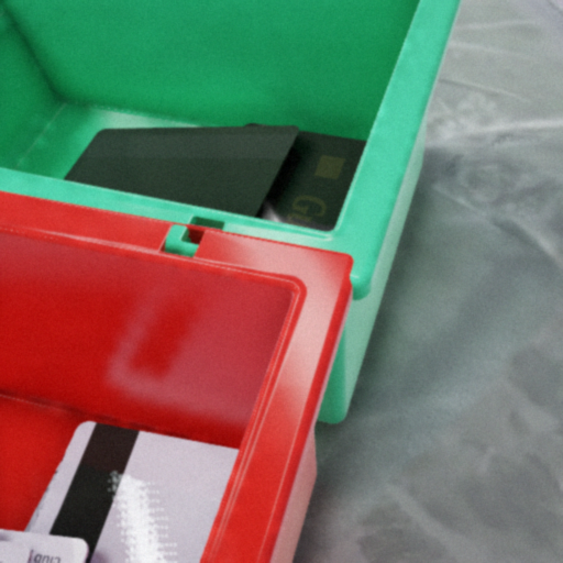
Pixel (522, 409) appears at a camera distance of 214 mm.
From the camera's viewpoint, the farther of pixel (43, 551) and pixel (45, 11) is pixel (45, 11).
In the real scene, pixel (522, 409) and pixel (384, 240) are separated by 91 mm, point to point.
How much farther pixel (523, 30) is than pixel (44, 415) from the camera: 103 mm.
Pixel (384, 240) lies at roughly 150 mm from the camera.
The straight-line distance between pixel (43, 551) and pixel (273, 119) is 168 mm.
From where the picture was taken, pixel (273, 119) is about 279 mm away.
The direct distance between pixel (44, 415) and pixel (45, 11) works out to 147 mm.
